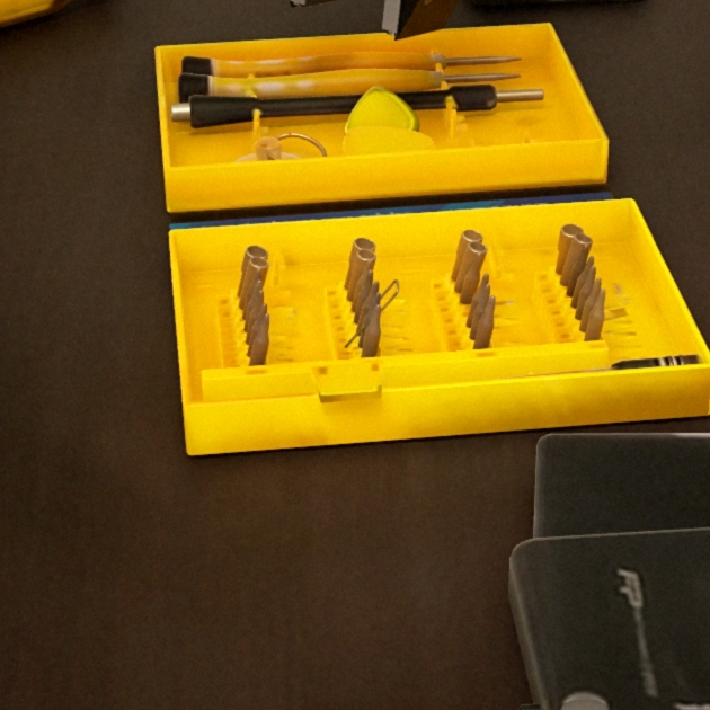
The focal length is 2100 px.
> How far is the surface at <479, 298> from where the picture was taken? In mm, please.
595 millimeters
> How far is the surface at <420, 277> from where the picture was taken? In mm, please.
645 millimeters
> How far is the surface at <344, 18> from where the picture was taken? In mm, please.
830 millimeters
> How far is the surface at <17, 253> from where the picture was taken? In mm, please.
669 millimeters
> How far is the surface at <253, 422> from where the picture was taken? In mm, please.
564 millimeters
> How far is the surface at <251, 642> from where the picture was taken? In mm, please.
502 millimeters
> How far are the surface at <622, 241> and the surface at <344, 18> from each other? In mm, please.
212 millimeters
